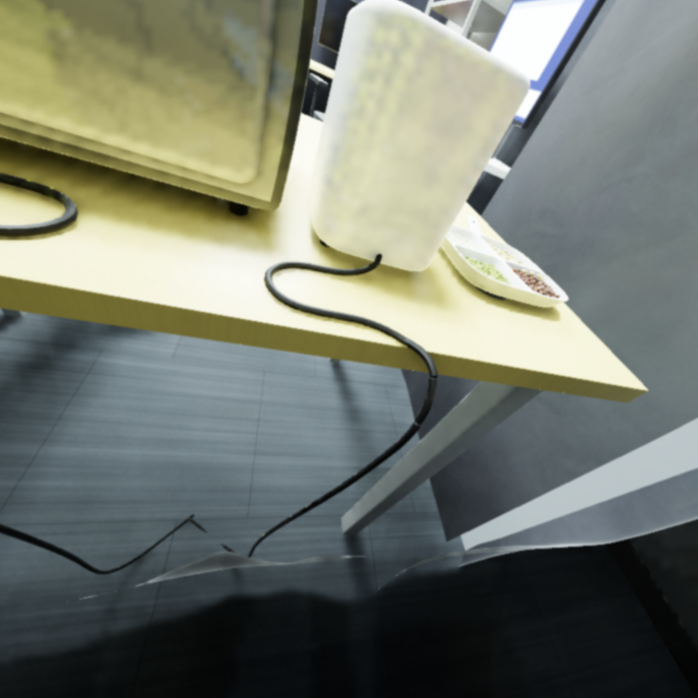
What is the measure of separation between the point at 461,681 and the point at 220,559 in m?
0.73

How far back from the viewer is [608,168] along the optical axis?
61.8 cm

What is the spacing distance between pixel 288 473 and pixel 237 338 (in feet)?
2.54

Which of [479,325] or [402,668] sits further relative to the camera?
[402,668]

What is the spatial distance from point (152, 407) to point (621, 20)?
1489 mm

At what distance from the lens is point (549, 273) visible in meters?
0.71

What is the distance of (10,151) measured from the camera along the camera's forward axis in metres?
0.23

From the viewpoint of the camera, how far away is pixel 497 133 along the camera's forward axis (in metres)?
0.22

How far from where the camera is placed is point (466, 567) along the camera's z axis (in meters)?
0.84

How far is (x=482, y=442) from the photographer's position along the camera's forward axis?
810 mm

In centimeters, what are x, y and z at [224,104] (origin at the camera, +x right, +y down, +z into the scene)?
(-8.4, -16.5, 20.6)

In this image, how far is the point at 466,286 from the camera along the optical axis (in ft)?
1.14

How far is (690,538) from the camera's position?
0.86 m

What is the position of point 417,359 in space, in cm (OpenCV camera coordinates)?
(5.6, 0.9, 23.7)

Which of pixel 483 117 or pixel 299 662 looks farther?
pixel 299 662

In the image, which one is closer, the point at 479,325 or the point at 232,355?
the point at 479,325

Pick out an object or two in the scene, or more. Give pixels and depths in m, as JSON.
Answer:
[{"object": "white compartment dish", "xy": [513, 274], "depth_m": 0.361}, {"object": "white toaster", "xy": [387, 94], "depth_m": 0.201}]

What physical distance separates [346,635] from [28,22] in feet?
3.24
